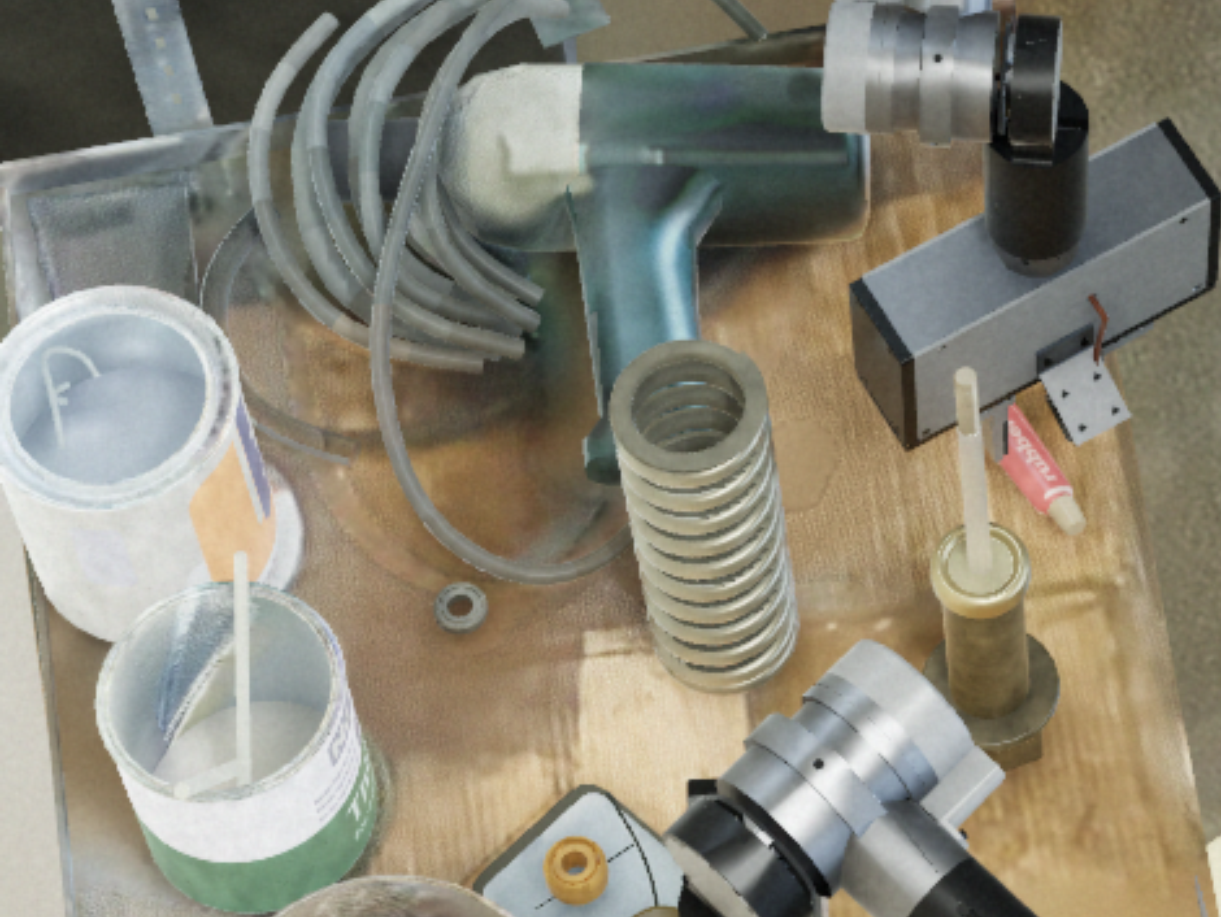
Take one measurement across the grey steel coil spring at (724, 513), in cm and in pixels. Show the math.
Physical size ≈ 6.4 cm
Endpoints: (631, 527), (781, 506)
Apparent size = √((781 - 631)² + (527 - 506)²) = 151 px
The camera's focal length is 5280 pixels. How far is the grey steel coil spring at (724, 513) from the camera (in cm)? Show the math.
Distance = focal length · physical size / apparent size = 5280 · 6.4 / 151 = 223.8 cm
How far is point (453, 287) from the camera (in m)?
2.387
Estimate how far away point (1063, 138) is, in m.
2.070
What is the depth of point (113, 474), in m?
2.300
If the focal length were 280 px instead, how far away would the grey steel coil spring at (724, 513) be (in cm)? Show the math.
Distance = focal length · physical size / apparent size = 280 · 6.4 / 151 = 11.9 cm
